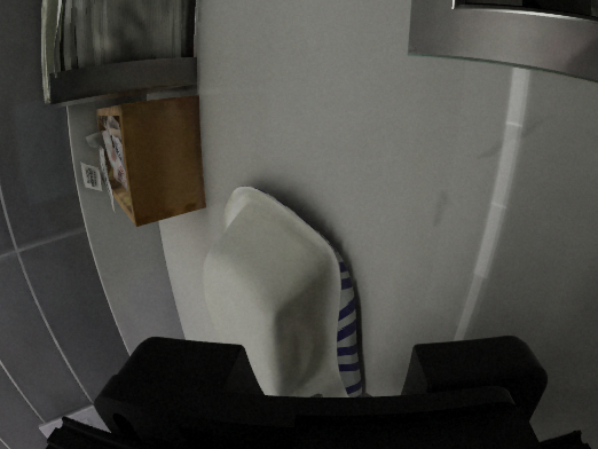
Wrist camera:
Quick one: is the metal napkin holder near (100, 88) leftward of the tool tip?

yep

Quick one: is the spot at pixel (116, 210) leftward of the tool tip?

yep

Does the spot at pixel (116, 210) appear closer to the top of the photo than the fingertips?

yep

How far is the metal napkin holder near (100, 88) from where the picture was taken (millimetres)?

166

